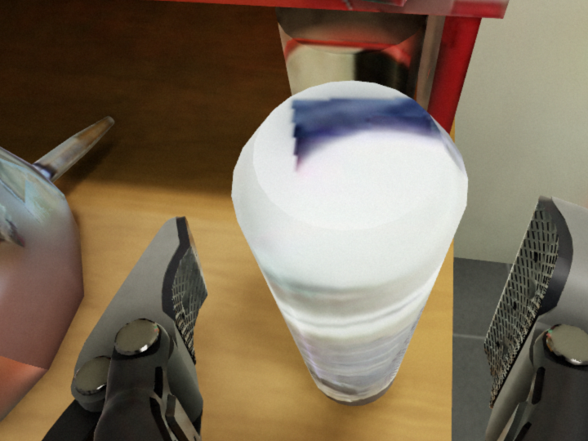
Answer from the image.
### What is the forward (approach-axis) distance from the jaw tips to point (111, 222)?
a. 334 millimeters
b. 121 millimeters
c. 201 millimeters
b

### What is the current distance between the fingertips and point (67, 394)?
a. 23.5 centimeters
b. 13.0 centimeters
a

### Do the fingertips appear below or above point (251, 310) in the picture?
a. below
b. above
b

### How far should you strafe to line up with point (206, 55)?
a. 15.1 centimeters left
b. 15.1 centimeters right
a

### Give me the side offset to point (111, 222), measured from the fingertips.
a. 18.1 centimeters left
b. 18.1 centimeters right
a

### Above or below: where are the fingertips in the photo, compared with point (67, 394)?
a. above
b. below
a

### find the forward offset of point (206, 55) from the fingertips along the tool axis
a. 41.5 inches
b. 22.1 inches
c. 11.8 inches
c

